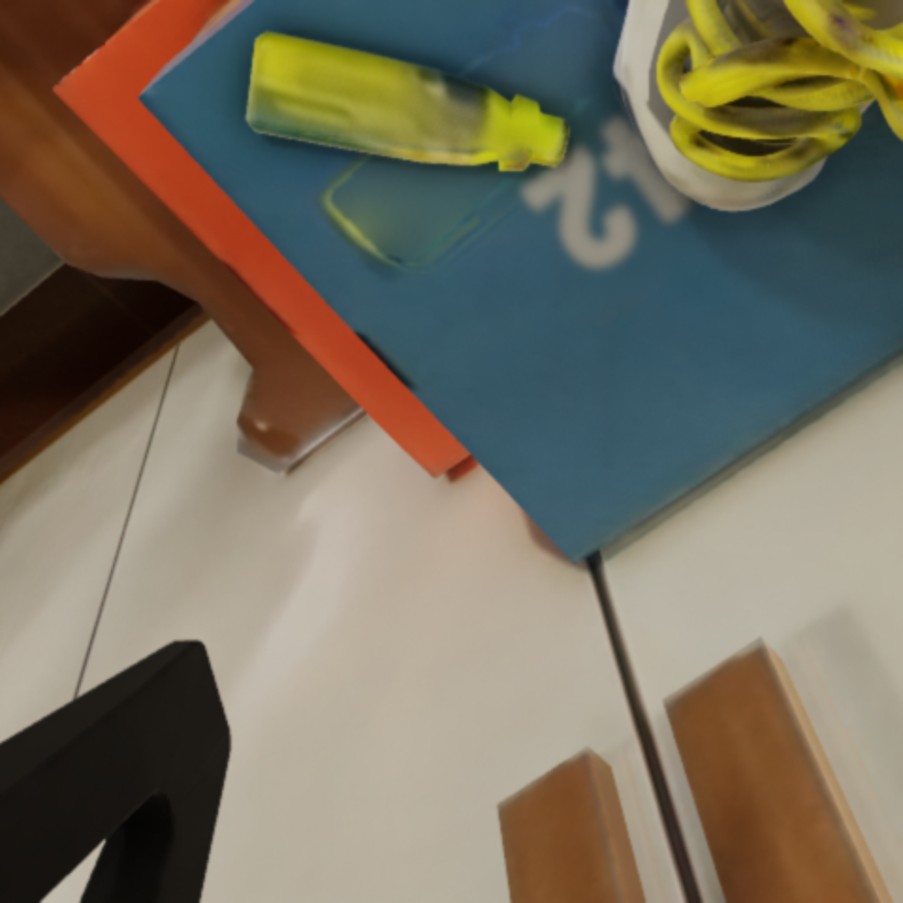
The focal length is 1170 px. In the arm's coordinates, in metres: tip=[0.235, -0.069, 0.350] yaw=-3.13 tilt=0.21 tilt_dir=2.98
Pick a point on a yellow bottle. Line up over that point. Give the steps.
Yellow bottle: pixel (377, 89)
Where the gripper would land: (455, 52)
Gap right in the picture: about -0.023 m
Gap up in the picture: about -0.006 m
Picture right, in the arm's axes = (cos(yaw), sin(yaw)) = (cos(-3.13), sin(-3.13)) = (-1.000, -0.012)
Picture up, in the arm's axes = (-sin(yaw), cos(yaw)) = (0.012, -1.000)
Move = gap right * picture right + gap up * picture up = -0.023 * (-1.000, -0.012) + (-0.006) * (0.012, -1.000) = (0.023, 0.006) m
New position = tip + move = (0.235, -0.069) + (0.023, 0.006) = (0.258, -0.063) m
Length of the move = sqrt(0.023^2 + 0.006^2) = 0.024 m
Lined up to begin with (within 0.02 m)? 0.024 >= 0.02, so no
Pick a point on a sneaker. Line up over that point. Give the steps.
Sneaker: pixel (798, 87)
Where the gripper would land: (455, 52)
Gap right in the picture: about 0.074 m
Gap up in the picture: about 0.002 m
Picture right, in the arm's axes = (cos(yaw), sin(yaw)) = (cos(-3.13), sin(-3.13)) = (-1.000, -0.012)
Picture up, in the arm's axes = (-sin(yaw), cos(yaw)) = (0.012, -1.000)
Move = gap right * picture right + gap up * picture up = 0.074 * (-1.000, -0.012) + 0.002 * (0.012, -1.000) = (-0.074, -0.003) m
New position = tip + move = (0.235, -0.069) + (-0.074, -0.003) = (0.161, -0.072) m
Length of the move = sqrt((-0.074)^2 + (-0.003)^2) = 0.074 m
Lined up to begin with (within 0.02 m)? 0.074 >= 0.02, so no
